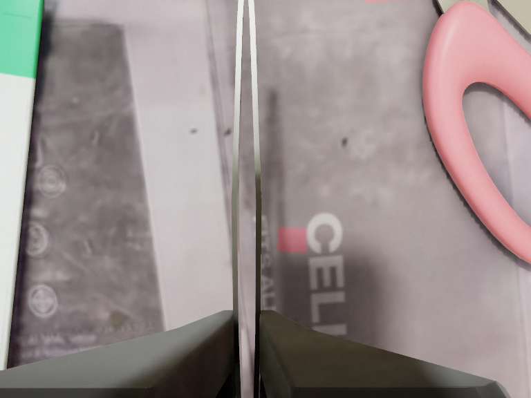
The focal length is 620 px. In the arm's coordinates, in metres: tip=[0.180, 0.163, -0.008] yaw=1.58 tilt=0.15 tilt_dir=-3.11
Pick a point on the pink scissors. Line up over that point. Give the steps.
Pink scissors: at (450, 58)
Going straight down, the gripper lands at: (253, 277)
Gap right in the picture ≈ 0.051 m
Gap up in the picture ≈ 0.060 m
Picture right, in the arm's axes = (cos(yaw), sin(yaw)) = (cos(1.58), sin(1.58)) = (-0.009, 1.000)
Picture up, in the arm's axes = (-sin(yaw), cos(yaw)) = (-1.000, -0.009)
Move = gap right · picture right + gap up · picture up = 0.051 · (-0.009, 1.000) + 0.060 · (-1.000, -0.009) = (-0.060, 0.050) m
New position = tip + move = (0.180, 0.163) + (-0.060, 0.050) = (0.120, 0.213) m
Distance to move = √((-0.060)² + 0.050²) = 0.078 m
Already lined up (within 0.02 m)? 0.078 ≥ 0.02, so no
